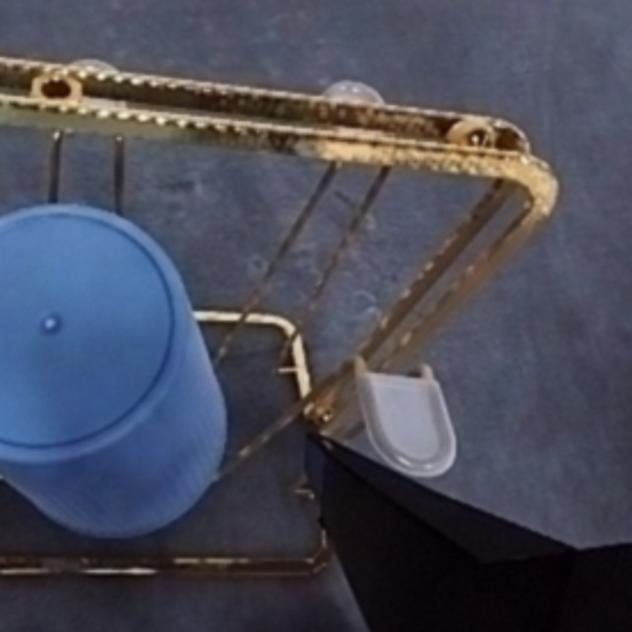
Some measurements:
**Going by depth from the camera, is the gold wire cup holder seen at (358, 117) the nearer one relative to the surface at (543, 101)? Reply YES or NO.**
YES

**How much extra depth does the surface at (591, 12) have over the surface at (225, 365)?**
It's 33.9 cm farther away.

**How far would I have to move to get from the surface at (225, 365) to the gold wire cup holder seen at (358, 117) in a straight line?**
~17.3 cm

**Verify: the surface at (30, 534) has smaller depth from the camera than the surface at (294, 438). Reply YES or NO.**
YES

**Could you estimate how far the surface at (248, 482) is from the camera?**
Estimated at 25.0 cm.

